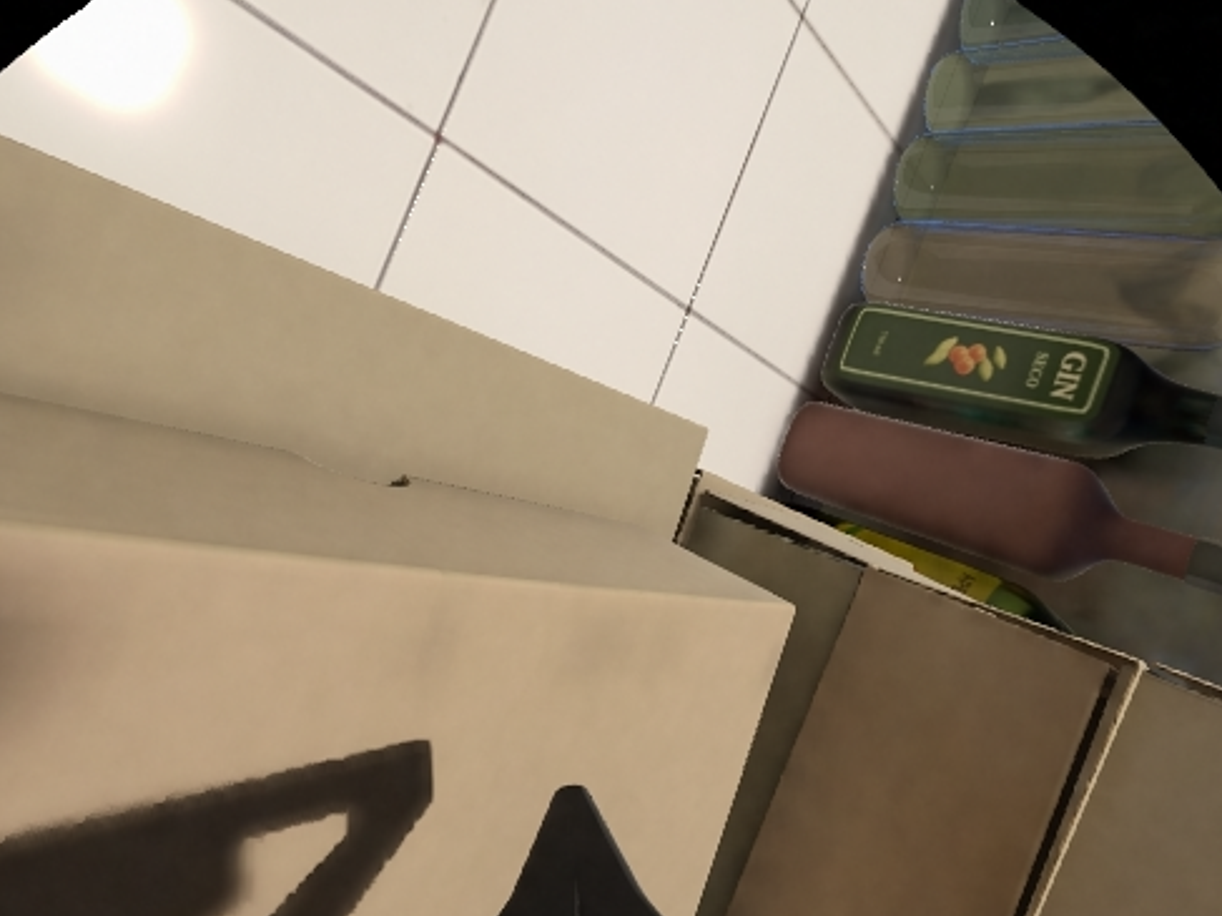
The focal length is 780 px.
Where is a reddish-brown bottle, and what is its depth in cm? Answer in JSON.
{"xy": [1057, 510], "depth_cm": 44.5}
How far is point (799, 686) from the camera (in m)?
0.249
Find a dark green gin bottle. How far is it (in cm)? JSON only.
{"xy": [947, 365], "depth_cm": 52.1}
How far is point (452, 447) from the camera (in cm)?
21.4
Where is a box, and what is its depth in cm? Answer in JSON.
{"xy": [274, 350], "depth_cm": 17.8}
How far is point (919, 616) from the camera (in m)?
0.228
